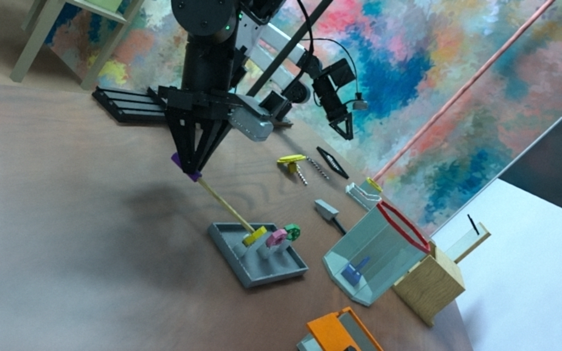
Question: Find the depth of the tall jar at 365,257. Round it.
Answer: 0.58 meters

Question: Find the depth of the point at 115,139. Round it.
Answer: 0.48 meters

Question: Find the depth of the scoop at 329,214. Round it.
Answer: 0.81 meters

Question: Find the depth of the pink ring at 282,234. Round it.
Answer: 0.48 meters

Question: Find the depth of the yellow lid at 291,168. Round it.
Answer: 0.89 meters

Question: Find the depth of the container at 355,191. Round it.
Answer: 1.15 meters

